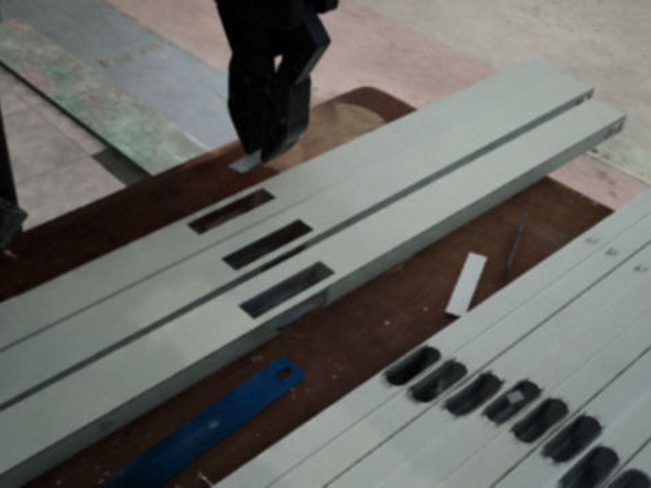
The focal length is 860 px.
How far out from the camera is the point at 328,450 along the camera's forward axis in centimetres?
47.0

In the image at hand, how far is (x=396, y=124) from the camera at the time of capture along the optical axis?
0.79 metres

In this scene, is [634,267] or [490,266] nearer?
[634,267]

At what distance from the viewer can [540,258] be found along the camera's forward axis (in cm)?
68.1

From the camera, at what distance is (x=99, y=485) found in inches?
19.12

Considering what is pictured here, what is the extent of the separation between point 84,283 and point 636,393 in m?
0.37

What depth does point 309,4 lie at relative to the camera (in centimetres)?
58.8

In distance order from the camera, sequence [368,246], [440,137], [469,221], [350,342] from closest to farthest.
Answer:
[350,342] → [368,246] → [469,221] → [440,137]

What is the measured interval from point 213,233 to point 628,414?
1.033 ft

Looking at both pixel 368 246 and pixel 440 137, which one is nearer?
pixel 368 246

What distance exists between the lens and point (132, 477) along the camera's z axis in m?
0.49

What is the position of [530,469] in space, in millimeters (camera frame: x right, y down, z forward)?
(112, 123, 470)

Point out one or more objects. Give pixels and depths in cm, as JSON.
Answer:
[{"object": "long white aluminium profile", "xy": [417, 438], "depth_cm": 48.1}, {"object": "white metal profile", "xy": [11, 327], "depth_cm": 55.4}]

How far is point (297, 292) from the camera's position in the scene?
0.63 m

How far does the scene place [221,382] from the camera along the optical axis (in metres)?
0.56

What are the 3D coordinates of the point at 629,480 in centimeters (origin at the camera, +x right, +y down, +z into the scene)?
(17.7, 13.7, 50.1)

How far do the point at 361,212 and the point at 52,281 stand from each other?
24.0 centimetres

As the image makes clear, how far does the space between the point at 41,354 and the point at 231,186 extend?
24.5 centimetres
